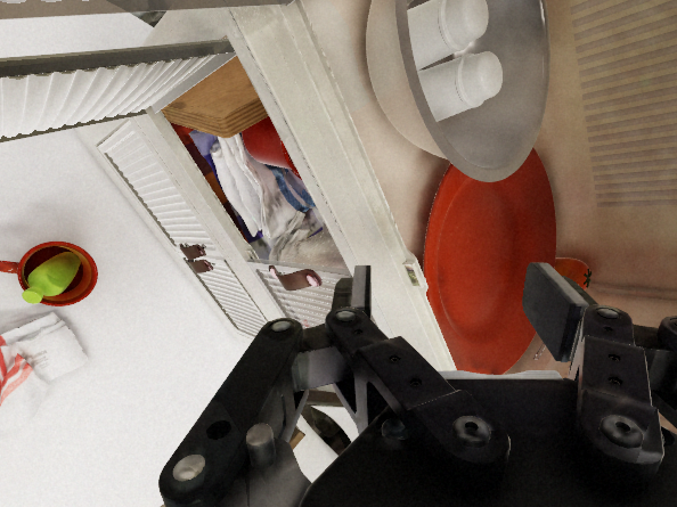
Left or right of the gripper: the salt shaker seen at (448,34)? Right.
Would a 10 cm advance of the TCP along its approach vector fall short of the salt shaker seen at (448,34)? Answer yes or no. Yes.
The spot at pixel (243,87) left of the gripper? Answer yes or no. Yes.
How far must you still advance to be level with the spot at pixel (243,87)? 30.5 cm.
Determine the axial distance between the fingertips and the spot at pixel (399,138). 21.3 cm.
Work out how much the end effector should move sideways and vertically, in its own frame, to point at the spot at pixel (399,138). 0.4 cm left / 3.5 cm up.
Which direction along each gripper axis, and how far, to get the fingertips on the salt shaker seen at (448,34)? 2.6 cm right / 10.8 cm up / 18.5 cm forward.
